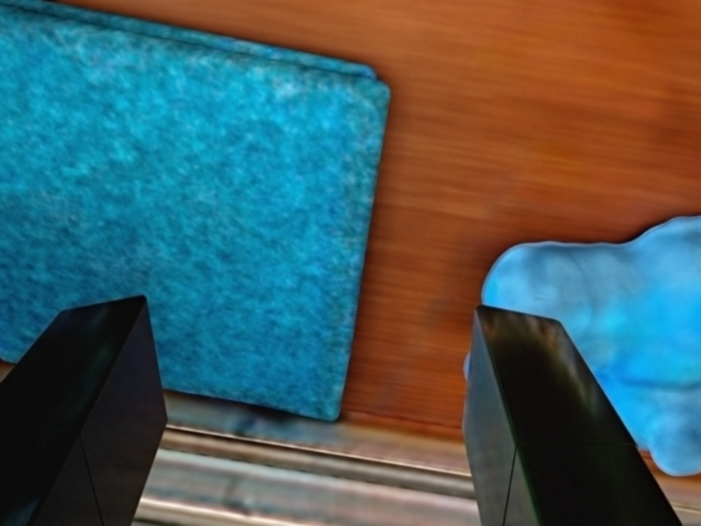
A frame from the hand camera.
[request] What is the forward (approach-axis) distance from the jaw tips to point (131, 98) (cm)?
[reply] Approx. 6.0 cm.
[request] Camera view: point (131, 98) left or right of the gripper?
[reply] Left.
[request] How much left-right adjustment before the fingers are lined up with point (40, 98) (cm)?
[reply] 5.7 cm left.
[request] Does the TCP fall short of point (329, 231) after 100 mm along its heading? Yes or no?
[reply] No.
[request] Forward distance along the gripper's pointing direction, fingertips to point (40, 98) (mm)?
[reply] Approx. 62 mm.
